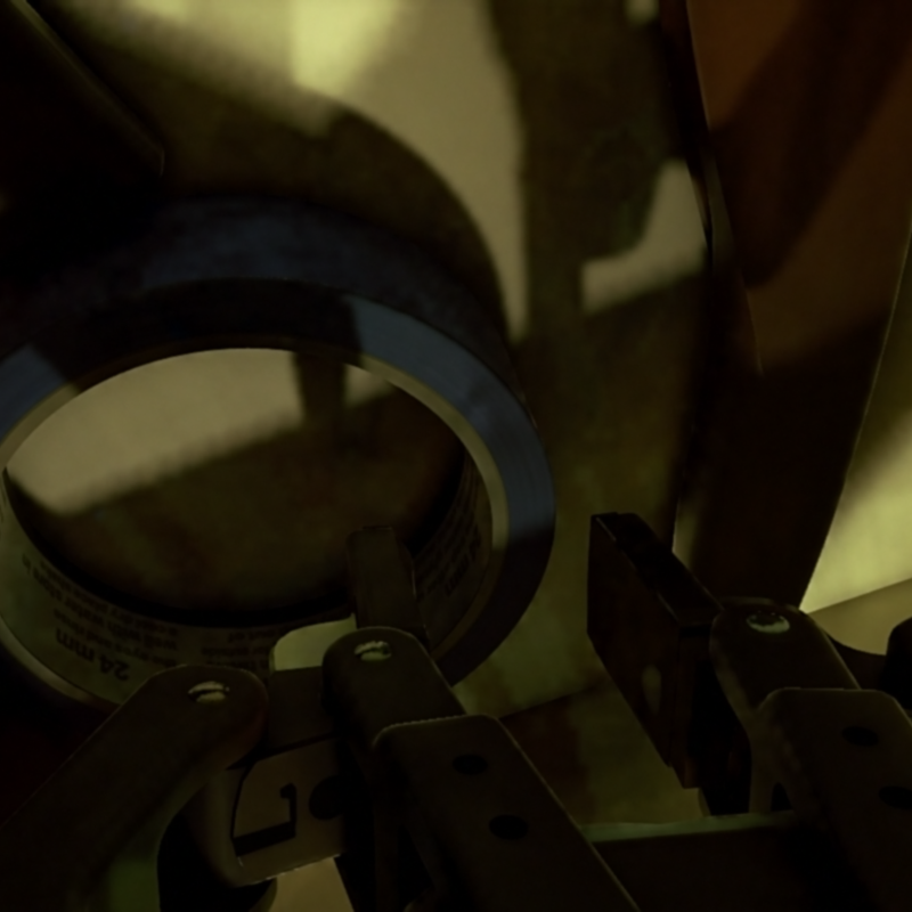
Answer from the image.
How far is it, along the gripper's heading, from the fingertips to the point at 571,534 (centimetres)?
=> 3.4 cm
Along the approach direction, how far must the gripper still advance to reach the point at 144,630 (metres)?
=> 0.028 m
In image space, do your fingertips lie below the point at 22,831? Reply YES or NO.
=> NO
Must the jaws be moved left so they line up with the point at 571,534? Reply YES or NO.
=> NO
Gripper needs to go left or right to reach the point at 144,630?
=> left
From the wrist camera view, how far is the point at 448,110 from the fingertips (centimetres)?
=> 6.9 cm
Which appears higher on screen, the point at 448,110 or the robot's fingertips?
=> the point at 448,110
